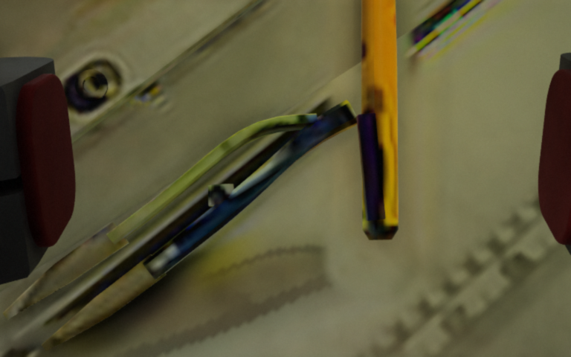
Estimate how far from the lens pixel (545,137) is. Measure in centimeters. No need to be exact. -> Pixel (545,137) appears at a camera distance of 14 cm.
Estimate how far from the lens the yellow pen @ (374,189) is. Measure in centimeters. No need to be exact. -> The yellow pen @ (374,189) appears at a camera distance of 19 cm.
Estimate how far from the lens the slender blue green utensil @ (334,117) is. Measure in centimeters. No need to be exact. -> The slender blue green utensil @ (334,117) appears at a camera distance of 20 cm.
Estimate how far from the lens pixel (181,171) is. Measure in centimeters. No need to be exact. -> Pixel (181,171) appears at a camera distance of 20 cm.
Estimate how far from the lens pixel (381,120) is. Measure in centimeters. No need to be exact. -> Pixel (381,120) appears at a camera distance of 19 cm.
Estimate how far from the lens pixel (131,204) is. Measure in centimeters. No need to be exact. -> Pixel (131,204) appears at a camera distance of 20 cm.
